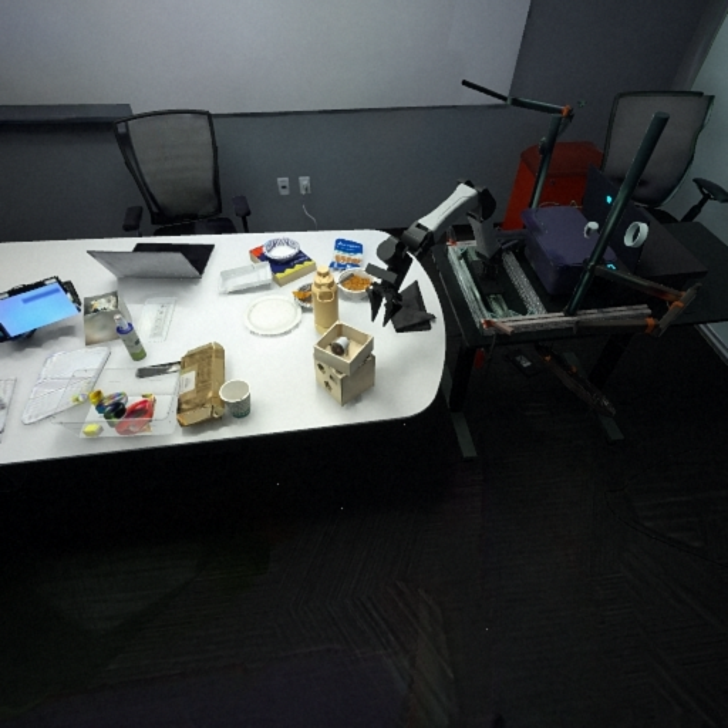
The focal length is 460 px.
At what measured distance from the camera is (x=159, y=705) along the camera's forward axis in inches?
61.09

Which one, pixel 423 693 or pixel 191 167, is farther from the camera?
pixel 191 167

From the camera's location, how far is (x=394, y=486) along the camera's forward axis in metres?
2.088

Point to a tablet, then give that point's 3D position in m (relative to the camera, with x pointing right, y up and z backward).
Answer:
[30,299], at (-1.140, 0.221, -1.576)

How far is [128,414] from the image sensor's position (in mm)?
1387

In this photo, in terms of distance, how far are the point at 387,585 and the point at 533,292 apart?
124.8cm

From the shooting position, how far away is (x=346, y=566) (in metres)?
1.856

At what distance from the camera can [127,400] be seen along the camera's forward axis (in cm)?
143.8

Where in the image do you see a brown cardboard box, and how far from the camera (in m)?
(199,363), 1.500 m

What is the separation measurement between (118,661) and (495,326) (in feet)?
5.780

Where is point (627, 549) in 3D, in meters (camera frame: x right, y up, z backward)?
(1.091, -0.768, -1.906)

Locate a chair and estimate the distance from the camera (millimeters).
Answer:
(184,181), 2608 millimeters

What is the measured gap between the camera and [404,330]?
1702 mm

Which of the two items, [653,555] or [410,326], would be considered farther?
[653,555]

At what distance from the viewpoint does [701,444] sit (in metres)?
2.246

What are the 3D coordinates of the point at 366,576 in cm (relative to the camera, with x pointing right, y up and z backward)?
(0.8, -84.5, -183.1)

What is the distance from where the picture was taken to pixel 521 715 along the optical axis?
1539 millimetres

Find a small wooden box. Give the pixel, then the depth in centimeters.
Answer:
(363, 340), 143.4 centimeters

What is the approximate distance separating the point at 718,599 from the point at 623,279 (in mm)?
1375

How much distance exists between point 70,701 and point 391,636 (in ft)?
3.649

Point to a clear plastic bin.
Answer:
[159, 378]

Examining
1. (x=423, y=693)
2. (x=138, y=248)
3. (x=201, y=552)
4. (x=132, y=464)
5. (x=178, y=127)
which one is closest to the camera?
(x=423, y=693)

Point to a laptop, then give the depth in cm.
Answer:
[124,265], 178.6 cm
